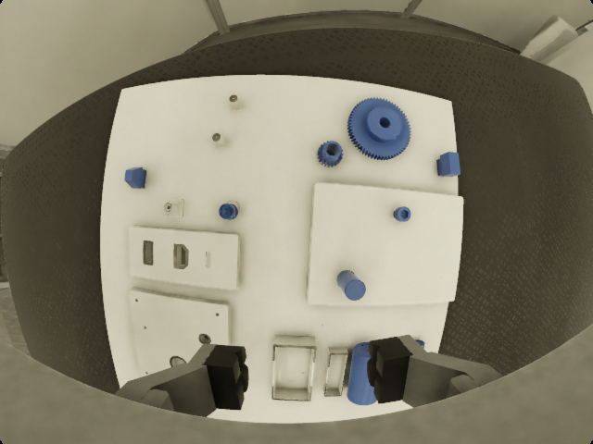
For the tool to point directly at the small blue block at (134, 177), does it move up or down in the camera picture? up
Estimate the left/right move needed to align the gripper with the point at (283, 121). 0.017m to the left
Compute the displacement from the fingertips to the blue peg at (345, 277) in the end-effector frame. 0.033m to the right / 0.006m up / 0.109m forward
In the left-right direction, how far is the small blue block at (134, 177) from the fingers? 0.156m to the left
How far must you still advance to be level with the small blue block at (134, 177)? approximately 0.119m
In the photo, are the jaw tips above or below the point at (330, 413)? above
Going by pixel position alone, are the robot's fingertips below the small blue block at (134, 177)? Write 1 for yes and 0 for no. 1
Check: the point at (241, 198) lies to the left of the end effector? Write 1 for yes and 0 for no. 1
